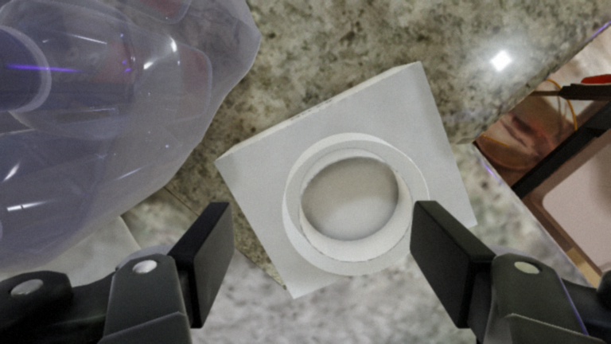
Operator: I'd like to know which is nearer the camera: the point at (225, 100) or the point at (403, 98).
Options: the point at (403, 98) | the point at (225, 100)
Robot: the point at (403, 98)
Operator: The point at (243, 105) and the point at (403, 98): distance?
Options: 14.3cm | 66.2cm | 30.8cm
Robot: 14.3cm
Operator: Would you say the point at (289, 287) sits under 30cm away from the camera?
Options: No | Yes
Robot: Yes
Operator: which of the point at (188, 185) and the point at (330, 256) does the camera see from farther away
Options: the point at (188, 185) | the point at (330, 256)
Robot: the point at (188, 185)
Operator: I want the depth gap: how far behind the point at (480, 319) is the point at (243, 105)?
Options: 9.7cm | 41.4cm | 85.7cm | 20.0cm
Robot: 20.0cm
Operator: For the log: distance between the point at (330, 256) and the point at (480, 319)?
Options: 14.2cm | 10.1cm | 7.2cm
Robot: 14.2cm
